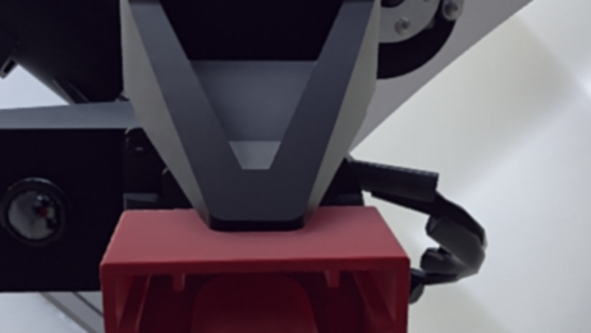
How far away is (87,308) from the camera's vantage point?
1380 millimetres

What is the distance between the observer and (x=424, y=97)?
38.75 inches

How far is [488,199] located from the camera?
0.648 metres

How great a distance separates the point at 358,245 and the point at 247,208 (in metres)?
0.014

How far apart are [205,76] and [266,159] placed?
37 mm

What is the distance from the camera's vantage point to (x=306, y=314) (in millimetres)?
90

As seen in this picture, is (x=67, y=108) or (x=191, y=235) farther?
(x=67, y=108)

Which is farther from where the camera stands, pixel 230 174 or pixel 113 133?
pixel 113 133

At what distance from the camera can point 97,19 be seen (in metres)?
0.239

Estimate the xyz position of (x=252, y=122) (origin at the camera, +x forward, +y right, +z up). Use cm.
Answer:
(11.7, -0.6, 0.6)

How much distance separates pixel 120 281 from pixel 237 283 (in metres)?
0.017

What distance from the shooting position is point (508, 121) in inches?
28.78

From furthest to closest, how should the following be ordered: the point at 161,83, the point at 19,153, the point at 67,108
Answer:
the point at 67,108, the point at 19,153, the point at 161,83

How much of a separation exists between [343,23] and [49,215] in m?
0.095

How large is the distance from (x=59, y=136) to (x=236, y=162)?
0.346 ft

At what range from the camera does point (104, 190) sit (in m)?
0.195

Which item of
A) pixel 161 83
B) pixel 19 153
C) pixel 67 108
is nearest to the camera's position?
pixel 161 83

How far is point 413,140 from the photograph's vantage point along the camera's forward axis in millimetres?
899

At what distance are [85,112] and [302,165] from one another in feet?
0.420

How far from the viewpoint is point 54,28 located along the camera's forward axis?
23.9cm

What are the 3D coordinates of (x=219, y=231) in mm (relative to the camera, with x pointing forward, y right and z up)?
(89, -9, -7)

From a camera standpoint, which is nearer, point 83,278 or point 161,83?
point 161,83

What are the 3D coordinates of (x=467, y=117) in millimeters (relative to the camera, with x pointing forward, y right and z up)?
(819, 173, 49)
